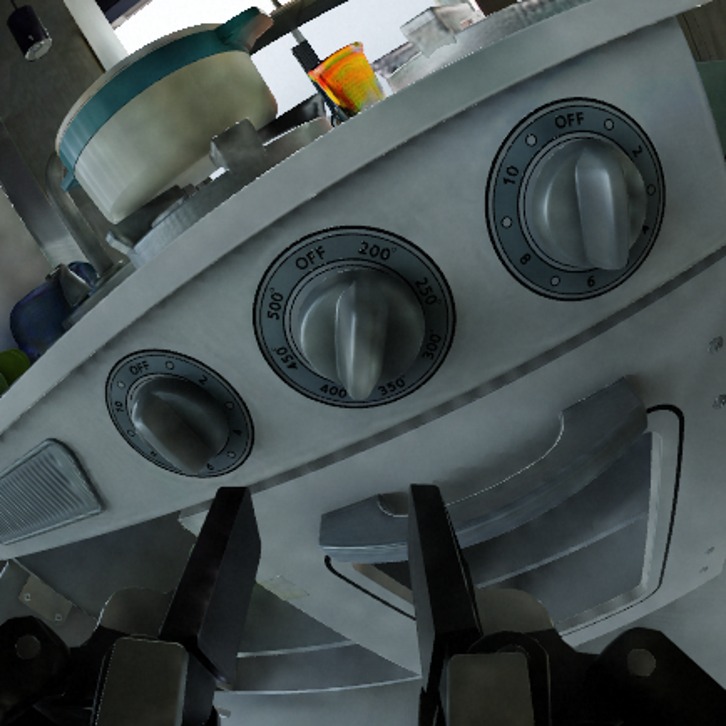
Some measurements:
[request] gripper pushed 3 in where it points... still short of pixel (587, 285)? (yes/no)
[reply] no
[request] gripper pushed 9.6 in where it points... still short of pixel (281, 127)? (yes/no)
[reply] no
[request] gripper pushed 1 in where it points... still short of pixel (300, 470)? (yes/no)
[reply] yes
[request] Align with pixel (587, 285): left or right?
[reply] right
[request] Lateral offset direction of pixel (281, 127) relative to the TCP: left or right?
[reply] left
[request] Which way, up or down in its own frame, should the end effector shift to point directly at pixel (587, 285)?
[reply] up
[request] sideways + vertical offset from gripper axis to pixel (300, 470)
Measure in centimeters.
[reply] left: 1.5 cm, down: 3.1 cm
